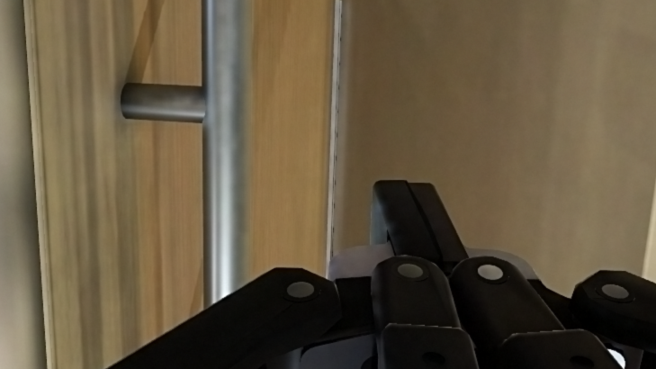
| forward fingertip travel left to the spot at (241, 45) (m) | 0.028 |
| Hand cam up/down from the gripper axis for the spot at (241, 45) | up |
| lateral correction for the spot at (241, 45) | left |
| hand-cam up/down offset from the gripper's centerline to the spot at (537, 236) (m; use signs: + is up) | -0.034 |
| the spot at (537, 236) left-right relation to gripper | right |
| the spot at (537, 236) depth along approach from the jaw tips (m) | 0.054 |
